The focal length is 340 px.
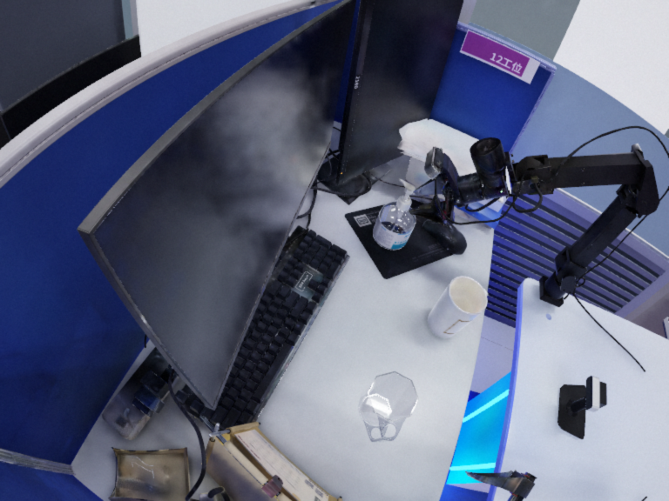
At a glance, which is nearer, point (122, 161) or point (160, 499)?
point (122, 161)

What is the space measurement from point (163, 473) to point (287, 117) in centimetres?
56.5

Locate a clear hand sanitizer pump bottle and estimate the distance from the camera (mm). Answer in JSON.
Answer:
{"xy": [386, 236], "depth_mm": 760}

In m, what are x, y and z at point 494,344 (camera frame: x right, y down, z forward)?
(0.785, 0.460, 1.523)

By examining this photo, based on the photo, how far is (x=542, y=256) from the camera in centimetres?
122.7

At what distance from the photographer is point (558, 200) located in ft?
3.373

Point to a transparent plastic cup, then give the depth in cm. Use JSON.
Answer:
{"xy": [376, 404], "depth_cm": 56.6}

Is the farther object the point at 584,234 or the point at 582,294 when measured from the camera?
the point at 582,294

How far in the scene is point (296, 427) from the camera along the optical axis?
0.525 meters

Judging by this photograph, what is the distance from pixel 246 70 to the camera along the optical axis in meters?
0.231

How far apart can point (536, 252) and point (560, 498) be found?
97.7 centimetres

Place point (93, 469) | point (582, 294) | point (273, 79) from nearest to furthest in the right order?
point (273, 79), point (93, 469), point (582, 294)

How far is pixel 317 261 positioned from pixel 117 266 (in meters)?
0.541

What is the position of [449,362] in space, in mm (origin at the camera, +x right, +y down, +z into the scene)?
(231, 226, 643)

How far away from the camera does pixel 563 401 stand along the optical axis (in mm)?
601

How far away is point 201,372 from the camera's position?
1.064 ft

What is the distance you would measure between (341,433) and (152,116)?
1.839 ft

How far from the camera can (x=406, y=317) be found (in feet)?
2.272

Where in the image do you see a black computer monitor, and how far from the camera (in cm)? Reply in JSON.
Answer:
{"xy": [231, 183], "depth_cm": 27.6}

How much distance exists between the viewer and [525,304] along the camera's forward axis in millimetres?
766
